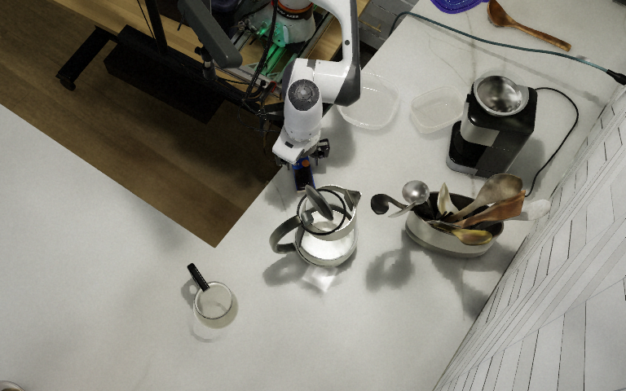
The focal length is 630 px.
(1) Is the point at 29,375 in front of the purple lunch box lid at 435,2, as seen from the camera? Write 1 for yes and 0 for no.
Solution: 1
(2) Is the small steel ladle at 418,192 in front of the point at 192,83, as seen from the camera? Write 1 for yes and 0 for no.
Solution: 1
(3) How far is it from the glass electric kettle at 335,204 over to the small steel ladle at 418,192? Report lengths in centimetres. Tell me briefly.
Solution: My estimate is 22 centimetres.
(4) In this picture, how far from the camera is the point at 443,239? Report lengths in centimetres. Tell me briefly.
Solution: Maybe 154 centimetres.
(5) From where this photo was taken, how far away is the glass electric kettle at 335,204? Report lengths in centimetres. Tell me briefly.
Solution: The depth is 159 centimetres.
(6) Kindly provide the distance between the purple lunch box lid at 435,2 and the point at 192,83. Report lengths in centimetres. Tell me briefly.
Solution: That's roughly 111 centimetres.
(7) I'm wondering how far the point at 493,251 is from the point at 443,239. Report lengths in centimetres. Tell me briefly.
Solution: Approximately 18 centimetres.
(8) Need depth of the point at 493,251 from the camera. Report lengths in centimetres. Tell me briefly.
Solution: 163 centimetres, roughly.
